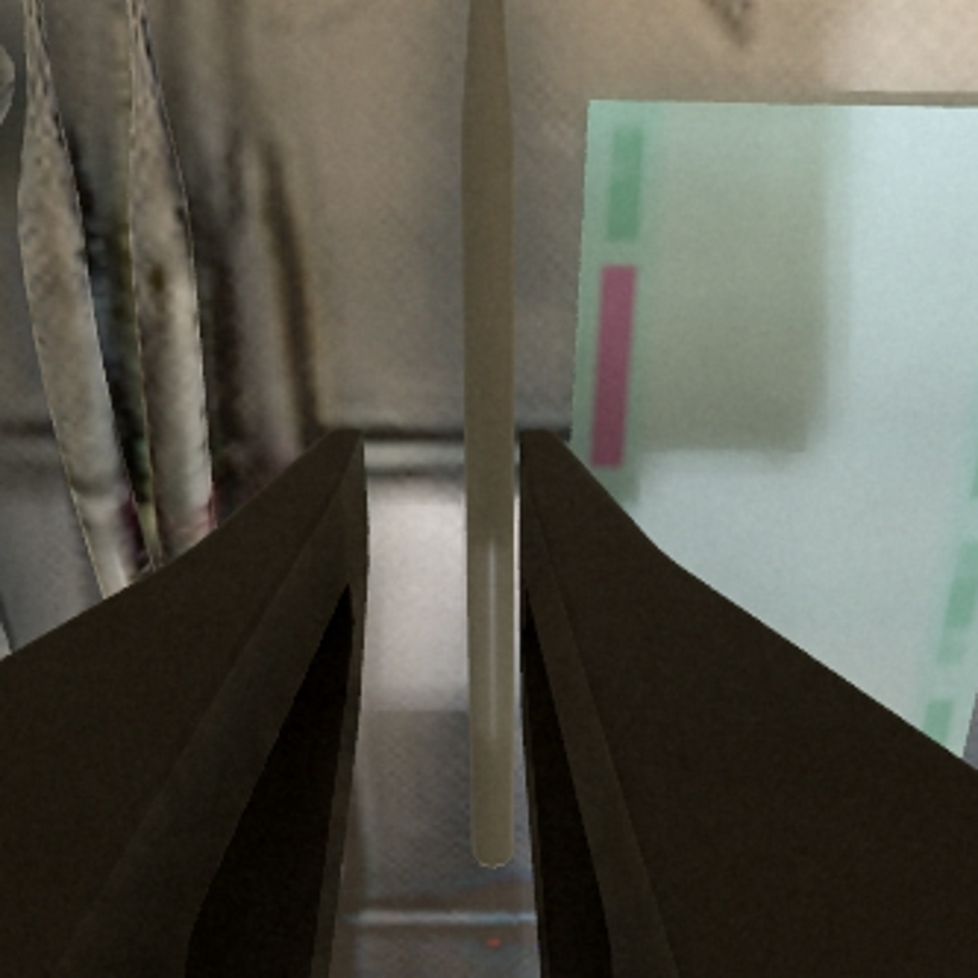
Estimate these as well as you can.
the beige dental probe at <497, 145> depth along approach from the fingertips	1.8 centimeters
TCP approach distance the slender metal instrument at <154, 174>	1.8 centimeters
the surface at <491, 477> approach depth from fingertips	1.2 centimeters
